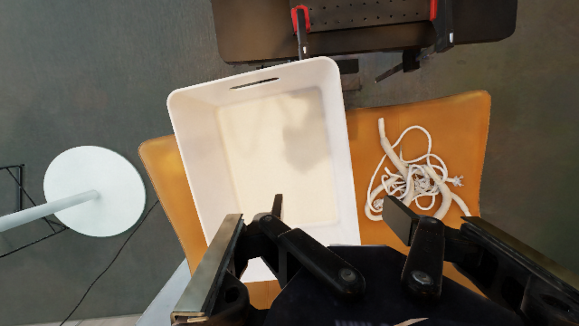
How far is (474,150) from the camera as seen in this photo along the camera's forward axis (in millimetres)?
496

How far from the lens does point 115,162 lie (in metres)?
1.138

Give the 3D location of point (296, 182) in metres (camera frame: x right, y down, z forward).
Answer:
(0.018, 0.051, 0.489)

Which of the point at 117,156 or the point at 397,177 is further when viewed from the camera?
the point at 117,156

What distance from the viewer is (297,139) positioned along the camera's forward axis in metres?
0.466

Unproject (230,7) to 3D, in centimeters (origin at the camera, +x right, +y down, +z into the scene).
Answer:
(-11.0, -28.8, 34.3)

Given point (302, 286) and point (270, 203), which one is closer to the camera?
point (302, 286)

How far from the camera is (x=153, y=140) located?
464 millimetres

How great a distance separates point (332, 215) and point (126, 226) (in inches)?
55.21

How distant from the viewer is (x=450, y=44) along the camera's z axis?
1.067 ft

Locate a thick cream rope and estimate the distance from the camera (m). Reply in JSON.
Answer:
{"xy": [443, 210], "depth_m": 0.525}

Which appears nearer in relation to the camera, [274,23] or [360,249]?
[360,249]

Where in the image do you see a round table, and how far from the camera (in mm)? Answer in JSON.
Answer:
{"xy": [97, 180], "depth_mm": 1149}

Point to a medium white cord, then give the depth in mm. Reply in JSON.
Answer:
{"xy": [427, 177], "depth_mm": 501}

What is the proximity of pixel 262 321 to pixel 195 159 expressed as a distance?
35.1 cm

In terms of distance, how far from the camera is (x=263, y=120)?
46.2cm

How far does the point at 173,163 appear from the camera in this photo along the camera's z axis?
468mm

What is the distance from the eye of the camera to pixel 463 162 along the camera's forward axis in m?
0.508

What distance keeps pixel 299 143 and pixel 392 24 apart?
30.0 centimetres

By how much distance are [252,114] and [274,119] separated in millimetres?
56
